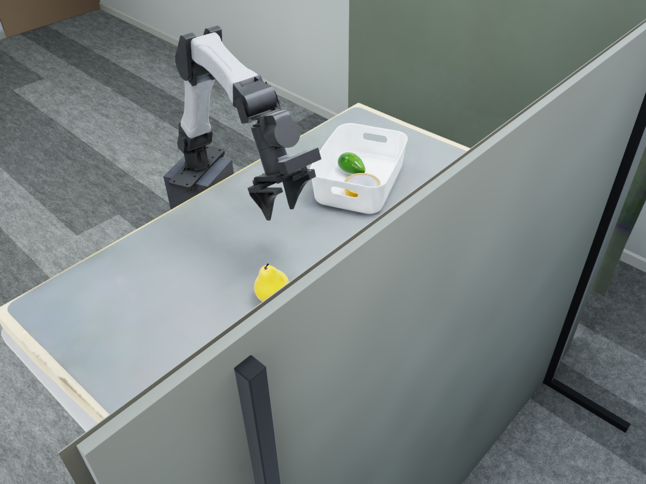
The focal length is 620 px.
Query: Distance from camera: which is greater, the green avocado seen at (344, 161) or point (349, 80)? Return JSON.
Result: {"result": "point (349, 80)"}
Query: Looking at this photo, what's the depth of point (264, 406) in centimetres? Return JSON.
Result: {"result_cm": 68}
Query: Camera-wise, point (436, 260) or point (560, 58), which is closer? Return JSON.
Result: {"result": "point (436, 260)"}
